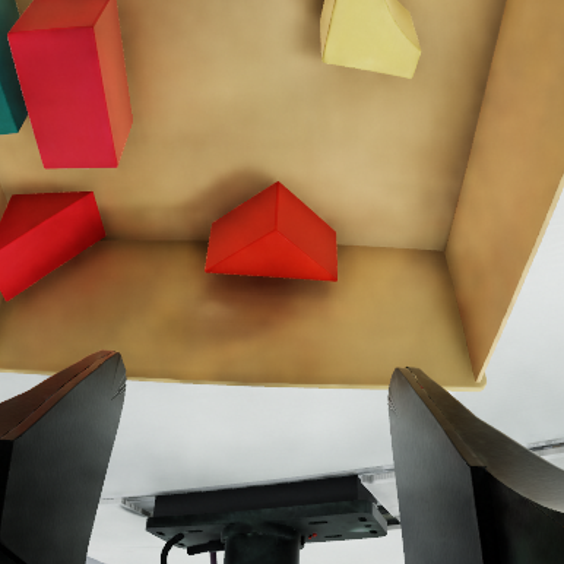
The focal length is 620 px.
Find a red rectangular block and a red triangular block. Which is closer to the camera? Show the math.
Red rectangular block: at (67, 48), depth ≈ 14.3 cm
Red triangular block: at (288, 234), depth ≈ 20.7 cm
Compare the depths: 14.3 < 20.7
Answer: red rectangular block
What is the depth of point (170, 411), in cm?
37.8
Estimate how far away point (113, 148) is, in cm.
17.4
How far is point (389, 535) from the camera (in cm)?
56.4
